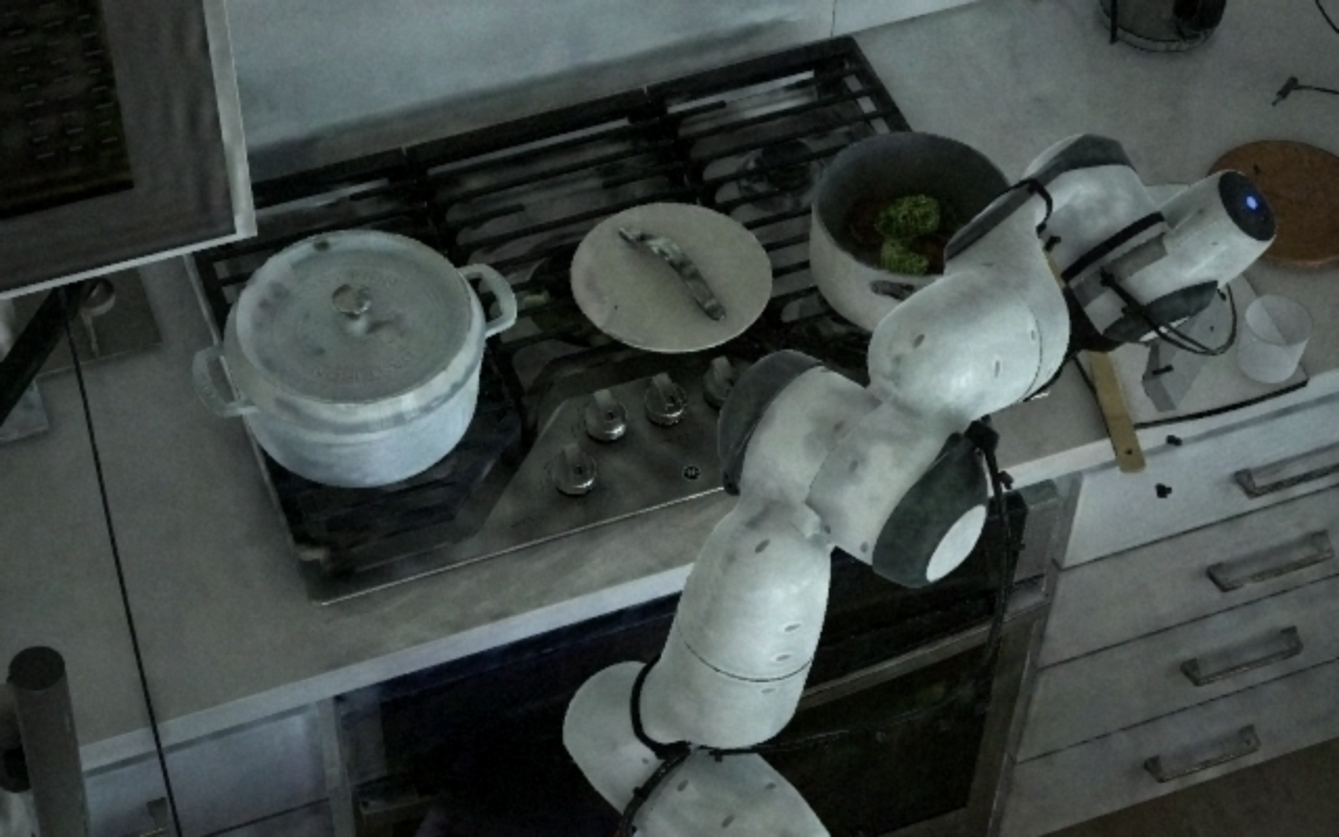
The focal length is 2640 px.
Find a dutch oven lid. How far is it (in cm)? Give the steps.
Location: (308, 321)
Edge pixels: (224, 331), (484, 331)
Size in the image = 484 − 224 = 260 px
True size ≈ 24.0 cm
Distance = focal length × true size ÷ size in the image = 2640 × 24.0 ÷ 260 = 243.7 cm
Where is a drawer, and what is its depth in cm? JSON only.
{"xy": [1306, 693], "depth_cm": 324.5}
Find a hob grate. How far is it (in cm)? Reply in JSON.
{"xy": [676, 91], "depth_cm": 284.5}
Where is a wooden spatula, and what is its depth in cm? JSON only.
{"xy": [1114, 425], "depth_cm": 259.9}
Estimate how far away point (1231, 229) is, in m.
2.21
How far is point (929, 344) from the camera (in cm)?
194.1
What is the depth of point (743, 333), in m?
2.63
